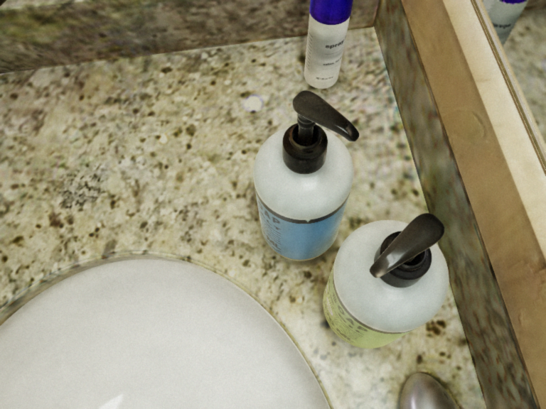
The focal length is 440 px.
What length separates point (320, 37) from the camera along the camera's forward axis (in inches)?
15.42

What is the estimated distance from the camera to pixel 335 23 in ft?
1.232

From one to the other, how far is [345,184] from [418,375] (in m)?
0.167

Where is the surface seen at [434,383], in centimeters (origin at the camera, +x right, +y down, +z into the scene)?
(12.1, 13.4, 32.7)

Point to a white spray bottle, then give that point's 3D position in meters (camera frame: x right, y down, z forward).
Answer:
(327, 57), at (0.051, -0.138, 0.411)

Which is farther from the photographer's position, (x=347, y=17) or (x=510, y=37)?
(x=347, y=17)

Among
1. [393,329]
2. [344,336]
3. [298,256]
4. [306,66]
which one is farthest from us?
[306,66]

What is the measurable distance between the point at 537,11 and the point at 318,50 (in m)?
0.200

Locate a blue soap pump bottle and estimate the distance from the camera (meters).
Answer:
(301, 203), 0.271 meters

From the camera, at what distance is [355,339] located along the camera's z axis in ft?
1.014

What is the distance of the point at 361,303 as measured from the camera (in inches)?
9.63

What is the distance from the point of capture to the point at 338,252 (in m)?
0.265

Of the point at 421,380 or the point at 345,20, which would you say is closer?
the point at 421,380

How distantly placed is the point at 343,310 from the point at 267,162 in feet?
0.341

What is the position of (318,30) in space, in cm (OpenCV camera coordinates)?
(4.0, -15.4, 38.6)

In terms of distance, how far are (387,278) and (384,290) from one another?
0.011 metres

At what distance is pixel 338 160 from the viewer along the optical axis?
27.6 cm

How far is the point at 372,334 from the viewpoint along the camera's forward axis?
270 millimetres

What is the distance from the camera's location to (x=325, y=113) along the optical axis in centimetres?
22.0
